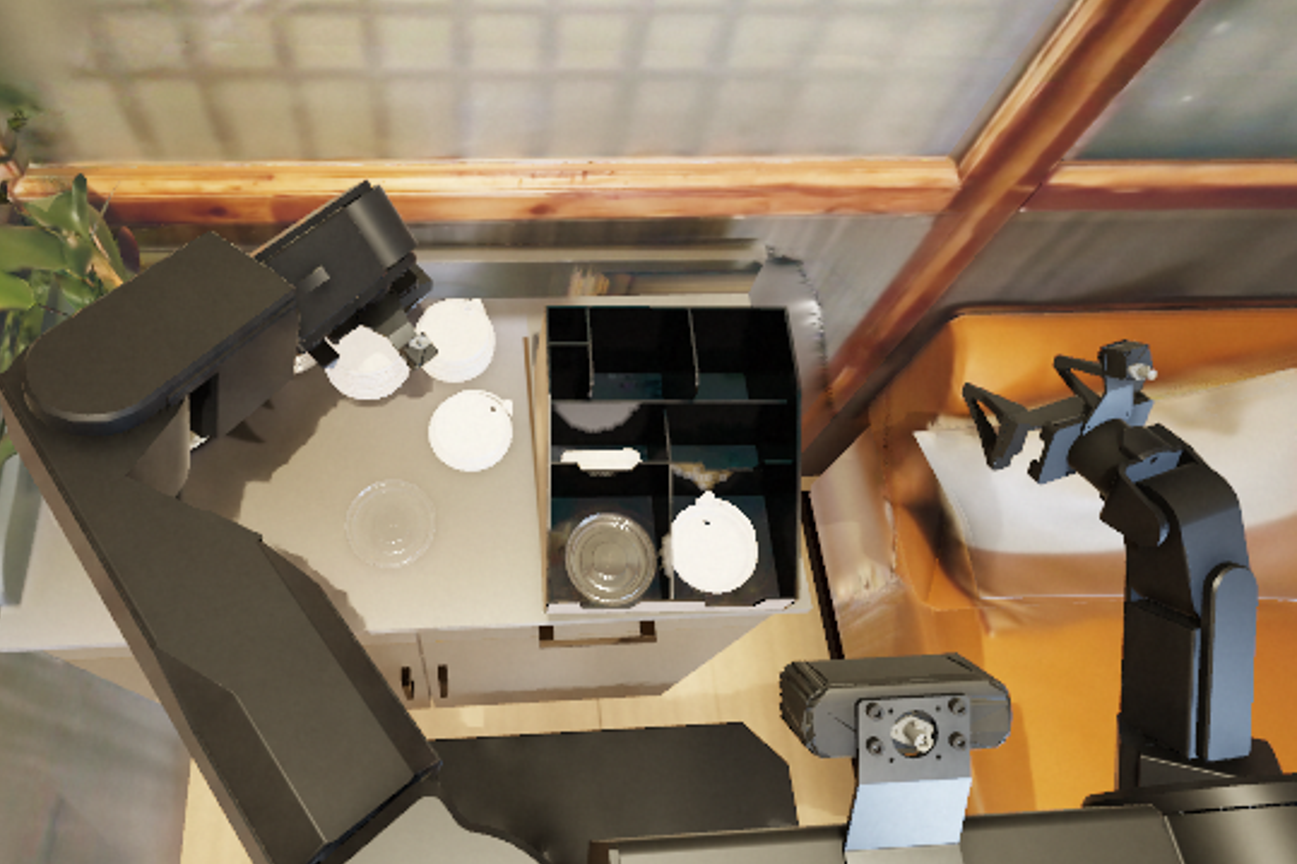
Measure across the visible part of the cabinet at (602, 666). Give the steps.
Physical size ≈ 39.6 cm
Edges: (428, 675), (709, 661)
Apparent size = sqrt((709 - 428)^2 + (675 - 661)^2) = 281 px
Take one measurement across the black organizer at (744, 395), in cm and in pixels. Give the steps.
Physical size ≈ 30.3 cm
Edges: (667, 305), (667, 611)
Apparent size = 611 - 305 = 306 px
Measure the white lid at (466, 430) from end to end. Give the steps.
Physical size ≈ 9.1 cm
Edges: (428, 430), (511, 430)
Apparent size = 511 - 428 = 83 px
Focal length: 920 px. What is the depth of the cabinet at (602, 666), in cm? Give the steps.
Depth = focal length * physical size / apparent size = 920 * 39.6 / 281 = 129.7 cm
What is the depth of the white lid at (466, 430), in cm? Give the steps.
Depth = focal length * physical size / apparent size = 920 * 9.1 / 83 = 100.9 cm
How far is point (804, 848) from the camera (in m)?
0.41
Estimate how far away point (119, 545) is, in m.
0.48
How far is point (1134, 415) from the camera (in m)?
0.78
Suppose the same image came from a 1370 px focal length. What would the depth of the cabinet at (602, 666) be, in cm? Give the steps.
Depth = focal length * physical size / apparent size = 1370 * 39.6 / 281 = 193.1 cm
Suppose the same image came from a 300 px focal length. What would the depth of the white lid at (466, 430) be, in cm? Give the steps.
Depth = focal length * physical size / apparent size = 300 * 9.1 / 83 = 32.9 cm
